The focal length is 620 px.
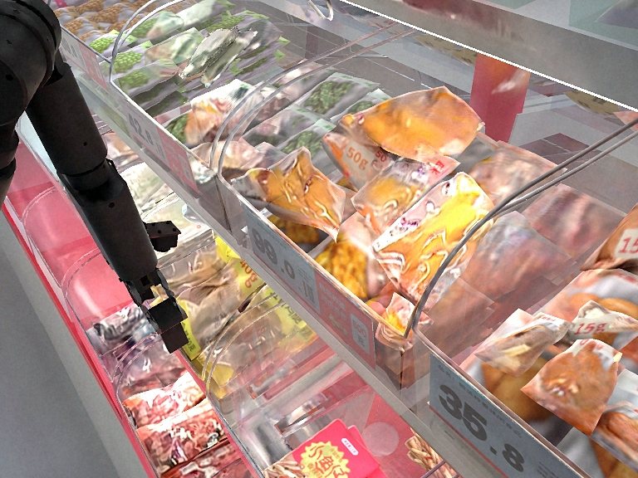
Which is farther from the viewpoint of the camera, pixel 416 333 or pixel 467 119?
pixel 467 119

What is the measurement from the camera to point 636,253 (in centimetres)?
43.5

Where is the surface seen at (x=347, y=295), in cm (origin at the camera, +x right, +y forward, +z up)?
(1.9, 41.0, -3.7)

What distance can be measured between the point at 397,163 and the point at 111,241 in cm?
26.1

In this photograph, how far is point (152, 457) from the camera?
2.727 ft

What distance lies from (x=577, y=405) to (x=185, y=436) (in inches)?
25.37

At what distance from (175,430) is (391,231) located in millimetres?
548

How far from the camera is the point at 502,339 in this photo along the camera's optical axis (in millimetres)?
363

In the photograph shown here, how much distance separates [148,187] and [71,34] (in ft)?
0.872

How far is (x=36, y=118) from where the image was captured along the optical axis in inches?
19.62

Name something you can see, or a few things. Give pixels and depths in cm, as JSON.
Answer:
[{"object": "clear bin", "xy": [150, 373], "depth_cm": 92.9}, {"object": "orange snack packet", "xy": [436, 123], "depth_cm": 55.3}]

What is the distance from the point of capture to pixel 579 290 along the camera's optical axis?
0.433 m

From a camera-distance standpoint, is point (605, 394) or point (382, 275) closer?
point (605, 394)

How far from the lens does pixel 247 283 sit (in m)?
0.828

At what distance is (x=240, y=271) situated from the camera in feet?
2.872

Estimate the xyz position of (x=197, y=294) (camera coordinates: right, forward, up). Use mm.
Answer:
(-162, 834, -74)

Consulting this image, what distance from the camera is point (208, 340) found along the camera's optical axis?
746 mm

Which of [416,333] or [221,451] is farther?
[221,451]
